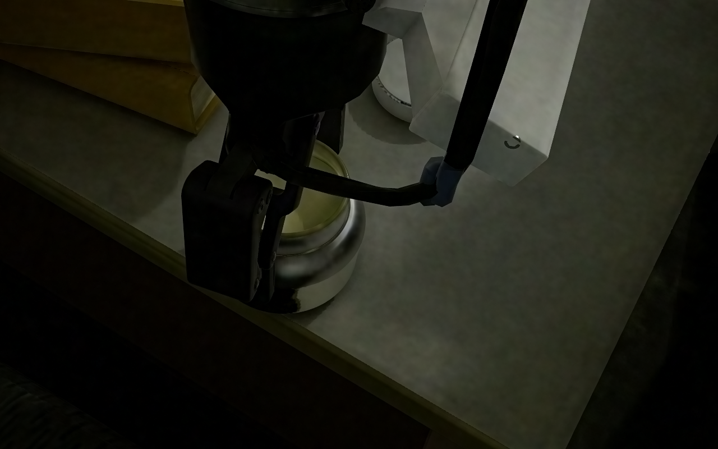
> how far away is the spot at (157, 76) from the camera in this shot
18.3 in
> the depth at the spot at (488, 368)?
16.8 in
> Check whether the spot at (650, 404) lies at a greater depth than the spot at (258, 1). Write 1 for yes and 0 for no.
1
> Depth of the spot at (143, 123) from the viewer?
19.6 in
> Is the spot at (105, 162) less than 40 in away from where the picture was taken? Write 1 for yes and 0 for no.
1
